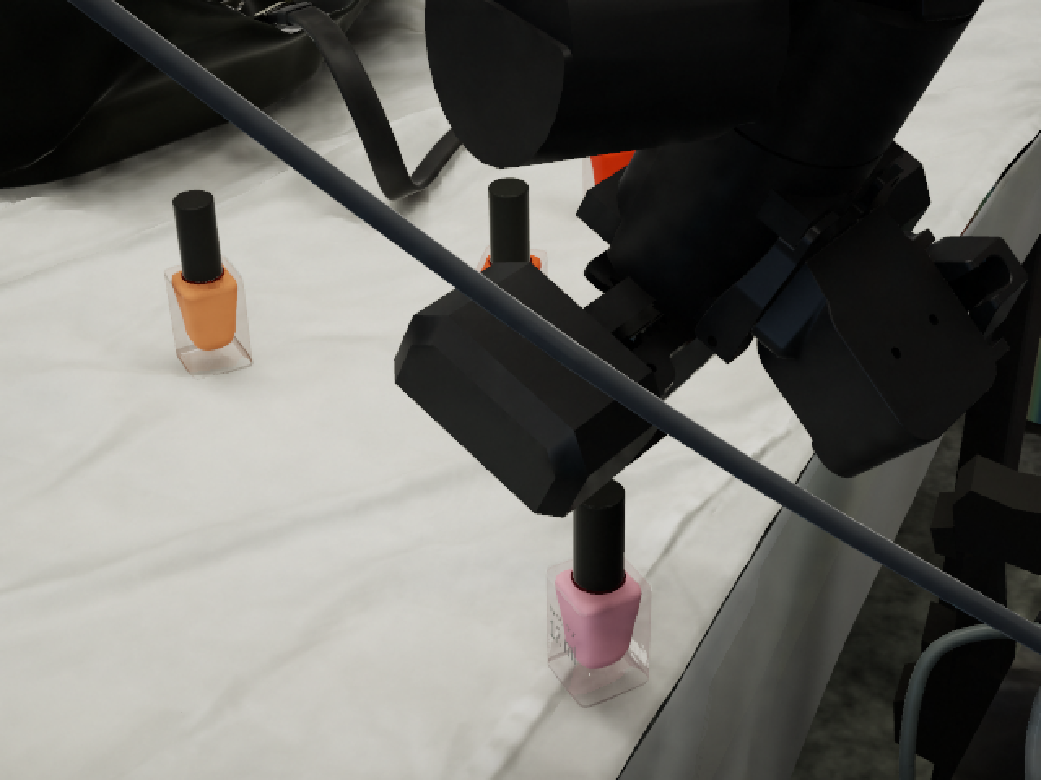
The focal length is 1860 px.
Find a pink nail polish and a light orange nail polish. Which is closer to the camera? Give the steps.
Pink nail polish: pixel (596, 647), depth: about 60.9 cm
Light orange nail polish: pixel (226, 343), depth: about 78.4 cm
Depths: 60.9 < 78.4
Answer: pink nail polish
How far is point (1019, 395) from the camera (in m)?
1.474
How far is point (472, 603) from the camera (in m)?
0.674
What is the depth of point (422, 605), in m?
0.672
